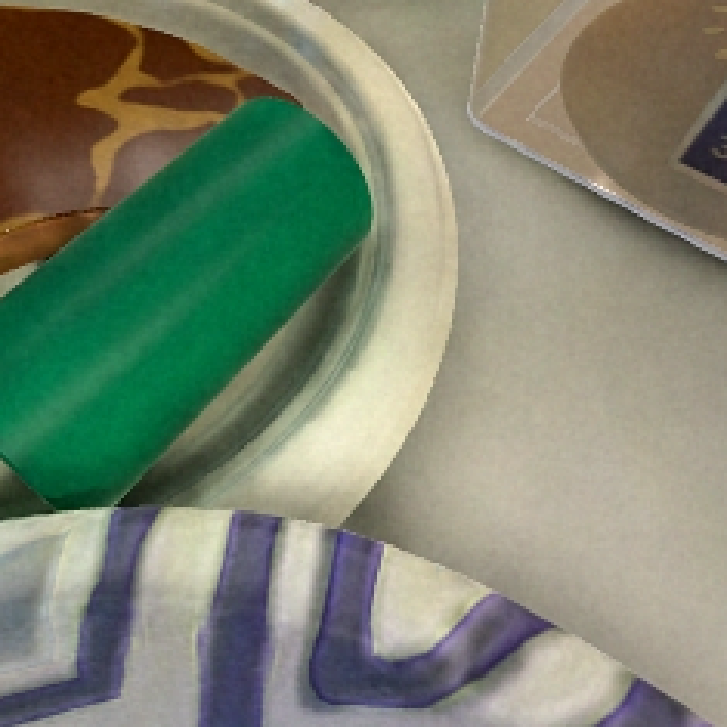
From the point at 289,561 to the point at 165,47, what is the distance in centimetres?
10.1

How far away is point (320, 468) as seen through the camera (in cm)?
7.8

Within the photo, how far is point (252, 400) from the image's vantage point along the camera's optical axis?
0.307 feet

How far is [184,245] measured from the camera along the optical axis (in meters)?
0.074

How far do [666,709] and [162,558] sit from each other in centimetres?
4.0

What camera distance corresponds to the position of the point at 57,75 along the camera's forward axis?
10.5 cm

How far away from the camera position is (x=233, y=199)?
0.078 metres

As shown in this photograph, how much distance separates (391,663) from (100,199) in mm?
81

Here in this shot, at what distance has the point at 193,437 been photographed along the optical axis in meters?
0.091

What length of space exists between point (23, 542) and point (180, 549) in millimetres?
14

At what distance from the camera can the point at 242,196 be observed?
0.079 m

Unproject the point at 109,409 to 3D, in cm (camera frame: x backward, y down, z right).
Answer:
(-6.8, 0.5, -2.9)

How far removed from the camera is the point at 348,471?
7.9cm

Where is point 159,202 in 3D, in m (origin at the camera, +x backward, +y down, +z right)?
(-0.076, -0.021, -0.027)
